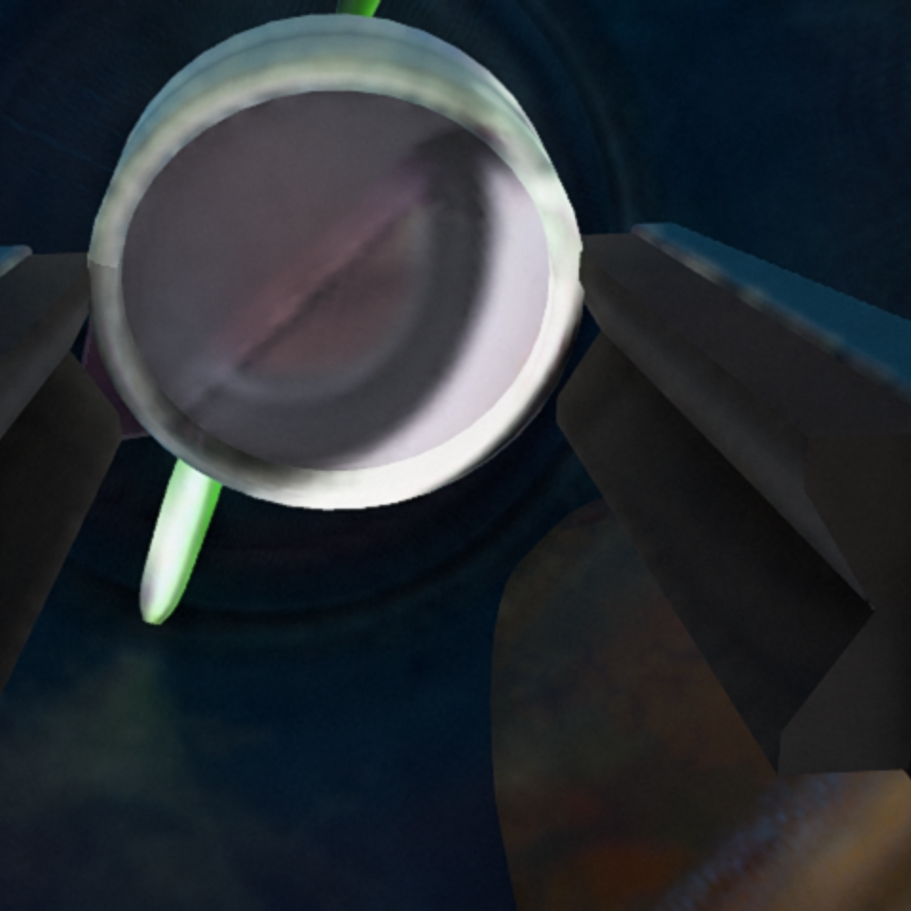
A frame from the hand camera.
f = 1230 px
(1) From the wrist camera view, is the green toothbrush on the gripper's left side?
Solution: Yes
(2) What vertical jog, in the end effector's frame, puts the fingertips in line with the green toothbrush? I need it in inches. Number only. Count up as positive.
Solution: -3
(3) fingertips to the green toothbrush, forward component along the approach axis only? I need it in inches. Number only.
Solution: 5
